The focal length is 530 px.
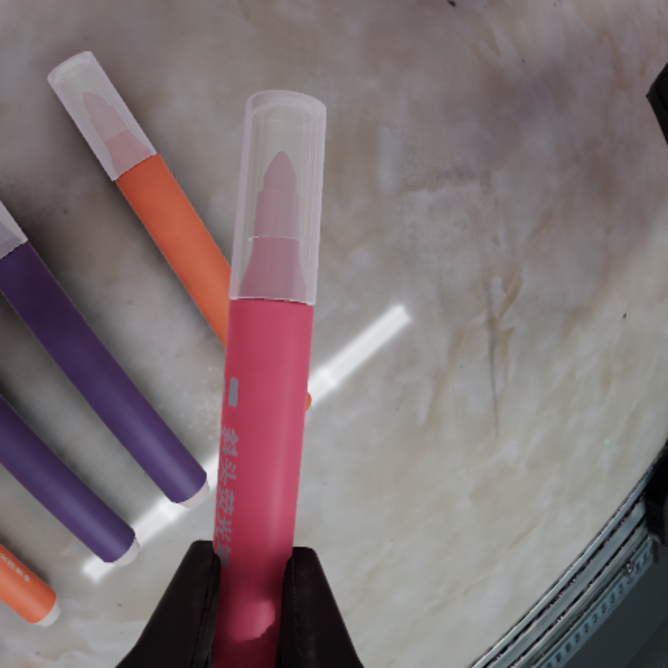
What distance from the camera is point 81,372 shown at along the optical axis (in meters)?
0.13

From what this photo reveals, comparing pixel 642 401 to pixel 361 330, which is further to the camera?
pixel 642 401

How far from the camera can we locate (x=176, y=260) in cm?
14.4

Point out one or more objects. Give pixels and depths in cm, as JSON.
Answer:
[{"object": "orange pen", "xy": [159, 196], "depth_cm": 13.6}]

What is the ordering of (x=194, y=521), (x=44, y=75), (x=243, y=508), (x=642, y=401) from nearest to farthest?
(x=243, y=508)
(x=44, y=75)
(x=194, y=521)
(x=642, y=401)

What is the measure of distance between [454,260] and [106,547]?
0.17 meters

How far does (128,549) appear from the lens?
0.15 metres

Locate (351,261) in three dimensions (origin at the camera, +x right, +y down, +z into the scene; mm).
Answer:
(6, -25, 184)

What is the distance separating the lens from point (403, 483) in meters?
0.22

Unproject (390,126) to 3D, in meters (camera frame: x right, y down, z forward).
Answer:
(0.022, -0.075, 0.181)

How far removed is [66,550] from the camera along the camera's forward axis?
156 millimetres

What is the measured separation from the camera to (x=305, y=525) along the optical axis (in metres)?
0.20

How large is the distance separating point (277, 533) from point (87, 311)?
0.321ft

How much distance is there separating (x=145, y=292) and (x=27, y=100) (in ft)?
0.23

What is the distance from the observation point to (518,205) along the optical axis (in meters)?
0.22

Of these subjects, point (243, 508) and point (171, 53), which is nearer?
point (243, 508)

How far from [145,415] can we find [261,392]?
0.08 metres

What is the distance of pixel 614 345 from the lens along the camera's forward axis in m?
0.27
